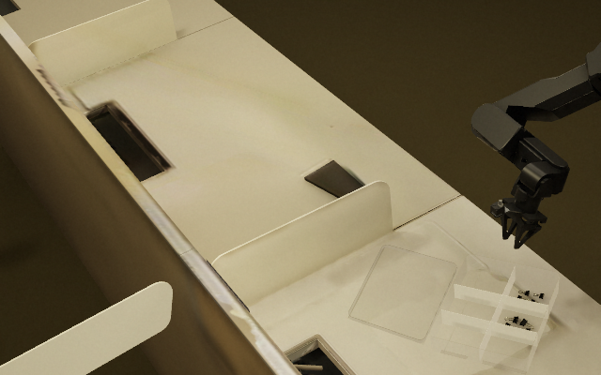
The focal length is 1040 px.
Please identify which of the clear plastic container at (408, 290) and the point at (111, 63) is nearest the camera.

The closer one is the clear plastic container at (408, 290).

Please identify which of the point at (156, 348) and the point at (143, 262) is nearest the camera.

The closer one is the point at (143, 262).

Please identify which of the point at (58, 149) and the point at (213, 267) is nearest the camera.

The closer one is the point at (213, 267).

